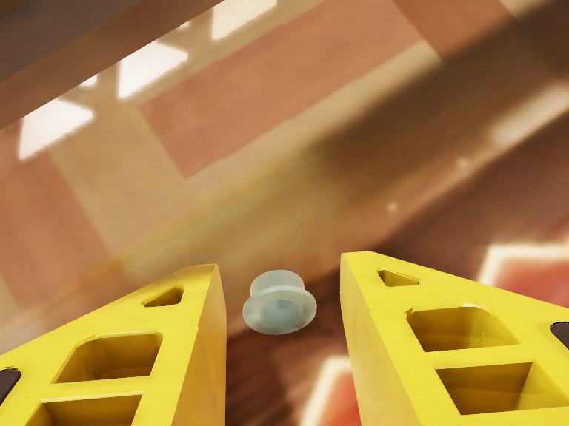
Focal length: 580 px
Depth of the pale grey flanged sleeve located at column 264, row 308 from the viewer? Looks like 10.5 cm.
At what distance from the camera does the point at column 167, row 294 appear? Maybe 8.5 cm.
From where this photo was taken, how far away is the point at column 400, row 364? I'd estimate 6.3 cm.
